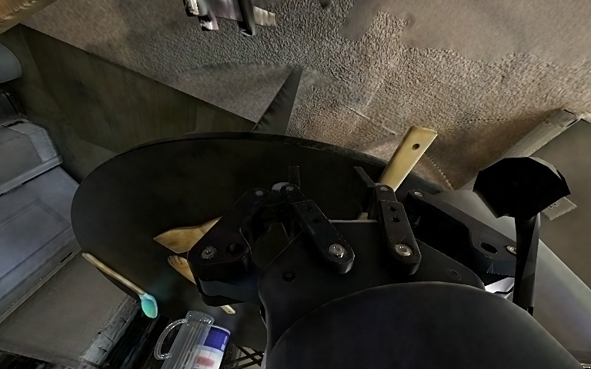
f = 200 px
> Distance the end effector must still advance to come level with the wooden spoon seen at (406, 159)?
The approach-axis offset between the TCP and the wooden spoon seen at (406, 159) is 1.5 in.
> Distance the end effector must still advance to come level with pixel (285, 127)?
The approach-axis offset between the TCP and pixel (285, 127) is 10.7 in.
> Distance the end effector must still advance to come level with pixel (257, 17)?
The approach-axis offset between the TCP and pixel (257, 17) is 8.0 in.
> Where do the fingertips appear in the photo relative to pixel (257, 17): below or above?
The fingertips appear below pixel (257, 17) in the photo.
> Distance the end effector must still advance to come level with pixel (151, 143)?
The approach-axis offset between the TCP and pixel (151, 143) is 4.3 in.
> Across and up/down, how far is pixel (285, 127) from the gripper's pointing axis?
To center pixel (285, 127) on the tool axis, the gripper moves 1.6 in left and 0.7 in down.
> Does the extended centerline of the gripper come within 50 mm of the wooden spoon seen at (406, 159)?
No
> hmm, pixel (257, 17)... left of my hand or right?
To reach pixel (257, 17), the hand has to go left.
